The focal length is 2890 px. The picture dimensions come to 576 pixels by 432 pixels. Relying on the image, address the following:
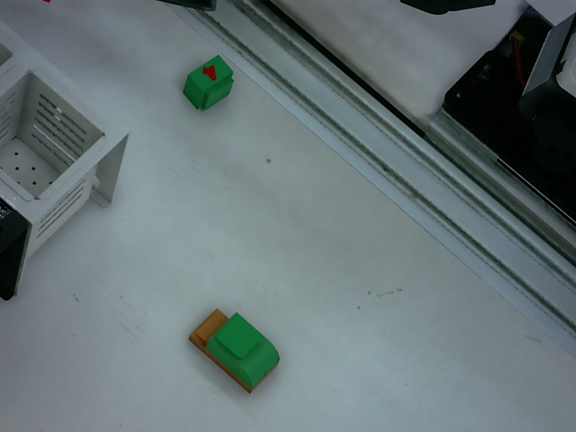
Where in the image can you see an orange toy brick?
(199, 339)

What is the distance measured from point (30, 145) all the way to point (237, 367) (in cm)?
23.6

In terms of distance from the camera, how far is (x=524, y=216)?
2324 millimetres

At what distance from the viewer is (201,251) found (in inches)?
88.22

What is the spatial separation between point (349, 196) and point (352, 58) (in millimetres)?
122

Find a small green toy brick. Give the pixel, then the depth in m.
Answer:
(209, 76), 2.271 m

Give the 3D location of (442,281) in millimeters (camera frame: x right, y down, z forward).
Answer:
(121, 51, 2266)

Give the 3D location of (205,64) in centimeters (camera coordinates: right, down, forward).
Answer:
(-6.5, -11.9, 227.5)

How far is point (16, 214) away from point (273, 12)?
37.4cm

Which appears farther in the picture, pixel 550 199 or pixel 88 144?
pixel 550 199

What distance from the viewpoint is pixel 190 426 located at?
217.7cm

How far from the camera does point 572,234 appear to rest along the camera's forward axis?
229.9cm

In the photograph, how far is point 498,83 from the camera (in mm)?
2320

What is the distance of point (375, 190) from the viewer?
7.513ft

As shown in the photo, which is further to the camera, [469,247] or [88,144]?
[469,247]

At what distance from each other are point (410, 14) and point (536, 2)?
0.109m

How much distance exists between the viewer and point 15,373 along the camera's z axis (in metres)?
2.171

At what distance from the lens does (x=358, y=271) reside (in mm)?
2257
